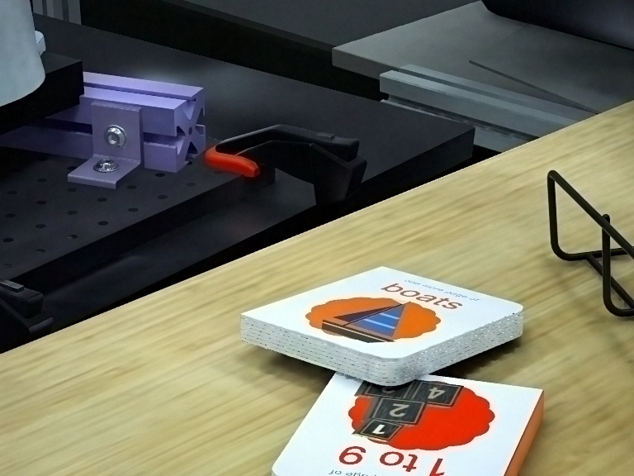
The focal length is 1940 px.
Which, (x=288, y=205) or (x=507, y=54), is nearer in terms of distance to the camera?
(x=288, y=205)

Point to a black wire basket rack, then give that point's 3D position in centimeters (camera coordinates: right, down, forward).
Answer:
(554, 233), at (11.6, -0.2, 95.3)

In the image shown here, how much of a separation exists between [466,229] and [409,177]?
0.25 m

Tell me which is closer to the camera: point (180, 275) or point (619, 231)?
point (619, 231)

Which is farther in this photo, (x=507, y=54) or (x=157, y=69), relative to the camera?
(x=507, y=54)

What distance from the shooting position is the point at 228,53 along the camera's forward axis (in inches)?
97.77

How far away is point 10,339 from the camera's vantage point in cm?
96.9

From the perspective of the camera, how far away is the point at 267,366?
2.851 ft

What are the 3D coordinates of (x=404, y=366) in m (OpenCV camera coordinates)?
(0.037, 0.054, 0.816)

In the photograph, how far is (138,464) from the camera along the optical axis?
0.79 meters

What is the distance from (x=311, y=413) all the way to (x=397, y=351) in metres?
0.05

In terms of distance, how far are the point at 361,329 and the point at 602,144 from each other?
31.7cm

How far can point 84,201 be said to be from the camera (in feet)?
3.75

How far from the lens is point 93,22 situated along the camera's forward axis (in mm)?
2679

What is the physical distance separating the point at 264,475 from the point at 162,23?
1.83 m

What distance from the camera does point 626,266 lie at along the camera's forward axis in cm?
95.8

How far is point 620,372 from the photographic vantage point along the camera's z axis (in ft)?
2.81

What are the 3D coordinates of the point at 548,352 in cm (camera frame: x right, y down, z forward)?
(10.4, 5.1, 87.5)
